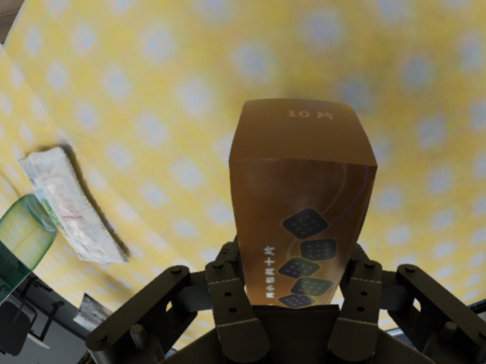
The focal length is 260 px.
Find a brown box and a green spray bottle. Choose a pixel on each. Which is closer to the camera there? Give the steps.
Brown box: pixel (277, 190), depth ≈ 8.4 cm
Green spray bottle: pixel (25, 247), depth ≈ 24.0 cm
Depths: 8.4 < 24.0
Answer: brown box
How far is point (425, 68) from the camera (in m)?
0.151
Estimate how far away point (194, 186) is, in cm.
24.9
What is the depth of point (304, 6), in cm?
13.4
